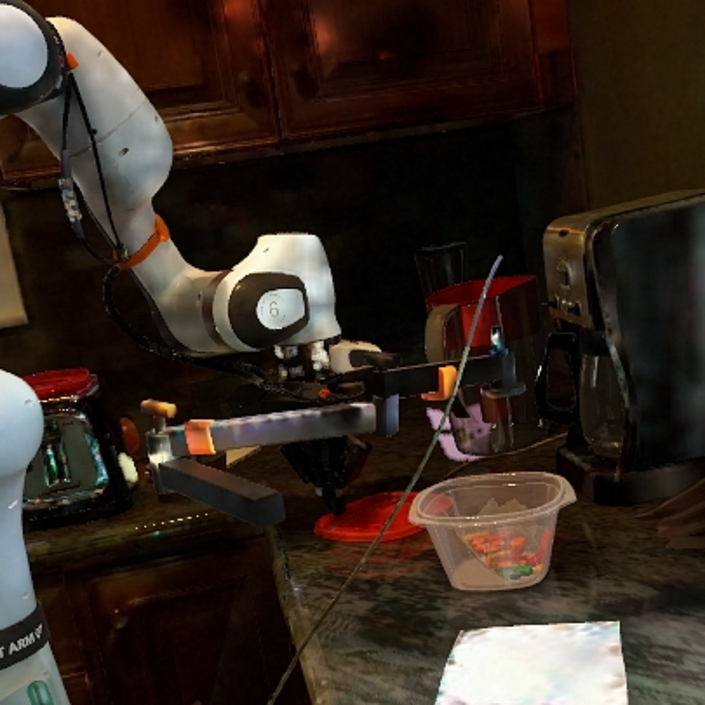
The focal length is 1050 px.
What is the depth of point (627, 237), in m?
1.214
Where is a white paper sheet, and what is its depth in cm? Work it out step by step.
Position in the image: (537, 683)
Endpoints: (443, 671), (624, 671)
Span in the image = 624 - 443 = 181 px
Actual span ≈ 15.6 cm
Distance from the camera = focal length × actual span / span in the image = 1050 × 15.6 / 181 = 90.5 cm
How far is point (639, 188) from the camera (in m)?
1.631
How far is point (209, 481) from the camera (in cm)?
73.8
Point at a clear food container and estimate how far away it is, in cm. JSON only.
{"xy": [476, 549], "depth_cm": 106.5}
